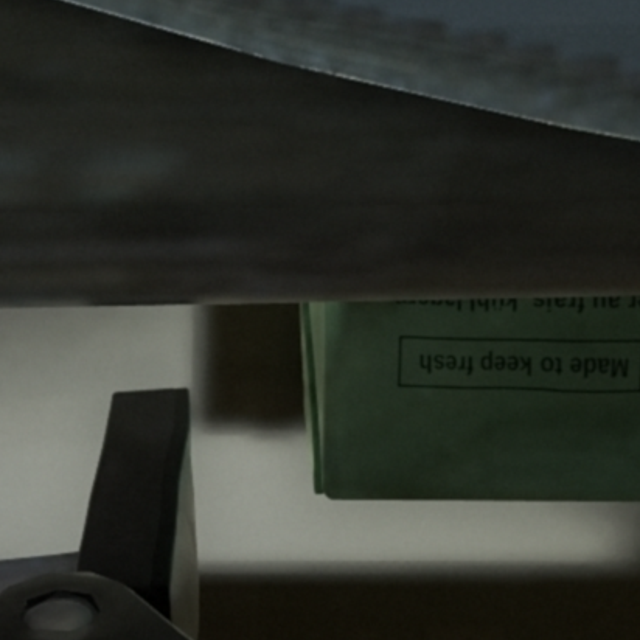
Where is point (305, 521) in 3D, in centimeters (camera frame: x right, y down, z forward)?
(-0.2, 2.3, 20.1)

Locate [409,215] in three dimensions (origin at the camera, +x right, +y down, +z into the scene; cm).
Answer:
(0.3, -0.4, 5.9)

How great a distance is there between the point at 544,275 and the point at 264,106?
0.54 inches

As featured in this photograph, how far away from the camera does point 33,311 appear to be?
0.196 metres

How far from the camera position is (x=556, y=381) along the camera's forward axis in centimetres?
15.7

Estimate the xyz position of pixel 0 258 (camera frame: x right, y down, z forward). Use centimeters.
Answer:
(-1.1, -0.2, 6.1)

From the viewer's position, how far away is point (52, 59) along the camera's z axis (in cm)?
5.5

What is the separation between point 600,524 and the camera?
20.2 centimetres

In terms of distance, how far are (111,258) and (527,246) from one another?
1.5 cm

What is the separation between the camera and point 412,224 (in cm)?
6.0

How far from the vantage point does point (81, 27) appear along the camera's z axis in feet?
0.177

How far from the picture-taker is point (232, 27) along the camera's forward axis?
0.108ft

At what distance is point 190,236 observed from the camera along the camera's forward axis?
60 millimetres

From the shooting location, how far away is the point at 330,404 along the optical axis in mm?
158
